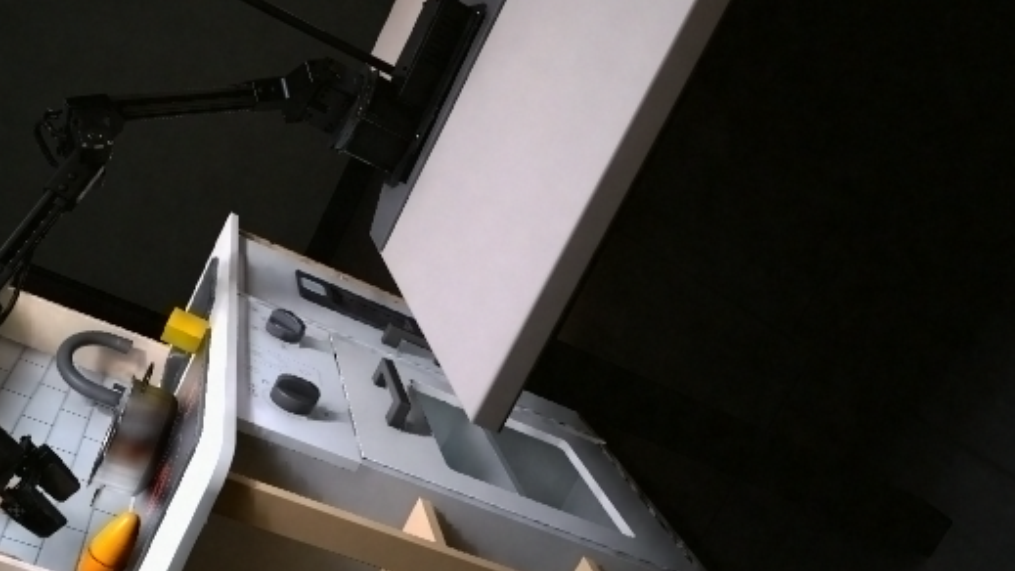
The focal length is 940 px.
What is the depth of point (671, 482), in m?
1.11
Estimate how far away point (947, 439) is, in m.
0.79
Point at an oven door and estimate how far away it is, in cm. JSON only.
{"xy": [579, 483], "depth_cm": 103.3}
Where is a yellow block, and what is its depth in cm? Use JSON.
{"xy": [182, 329], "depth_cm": 100.7}
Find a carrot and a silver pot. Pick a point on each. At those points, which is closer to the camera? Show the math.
Carrot: at (120, 548), depth ≈ 82.2 cm
Silver pot: at (139, 415), depth ≈ 91.5 cm
Comparison: 82.2 < 91.5
Answer: carrot
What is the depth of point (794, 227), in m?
1.08
